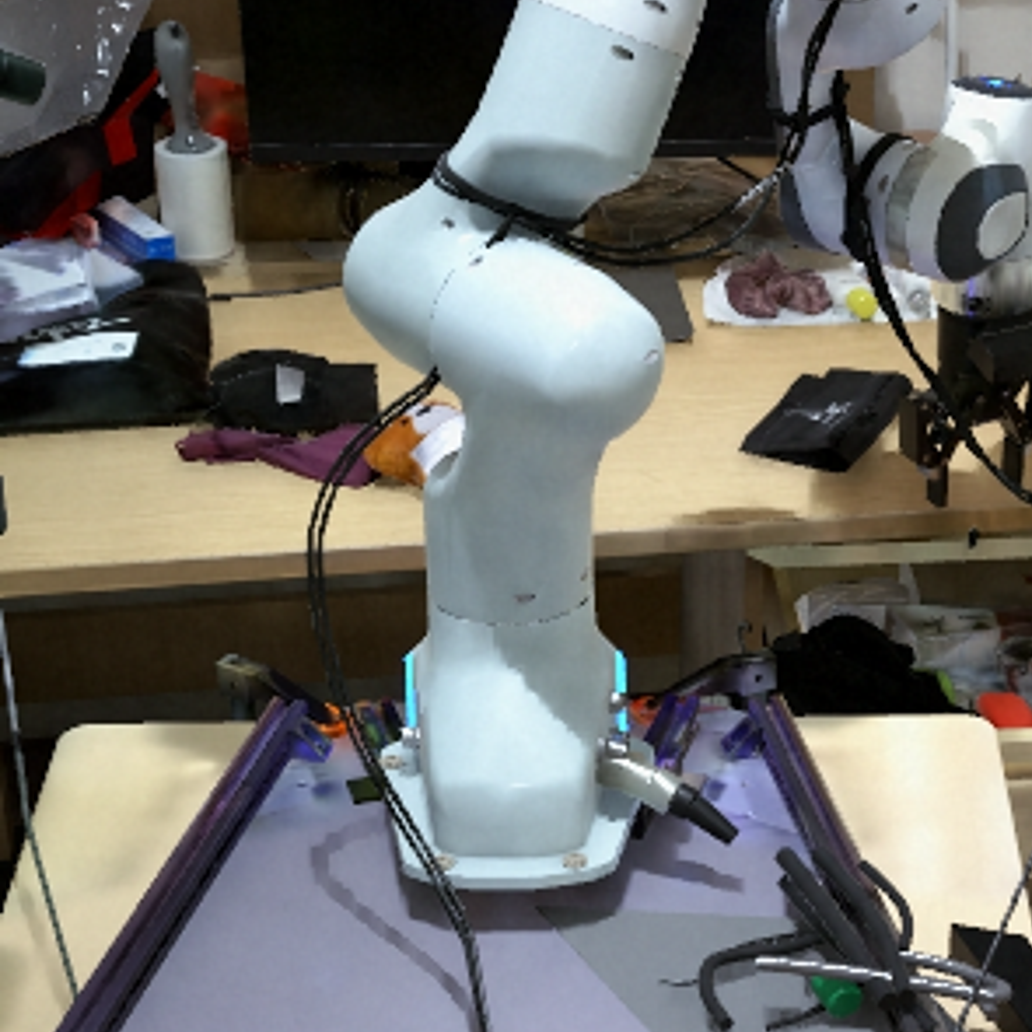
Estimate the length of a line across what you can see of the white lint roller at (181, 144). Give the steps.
True size ≈ 6.4 cm
Opposite edges: (154, 147), (223, 141)
Size in pixels = √((223 − 154)² + (147 − 141)²) = 69 px
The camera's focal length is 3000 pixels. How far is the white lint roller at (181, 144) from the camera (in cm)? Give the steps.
Distance from the camera = focal length × true size / size in pixels = 3000 × 6.4 / 69 = 278.3 cm
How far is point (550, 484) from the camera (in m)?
1.899
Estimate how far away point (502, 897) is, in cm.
199.6
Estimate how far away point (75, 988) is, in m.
1.859
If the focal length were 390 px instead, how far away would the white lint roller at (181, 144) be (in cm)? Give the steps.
Distance from the camera = focal length × true size / size in pixels = 390 × 6.4 / 69 = 36.2 cm
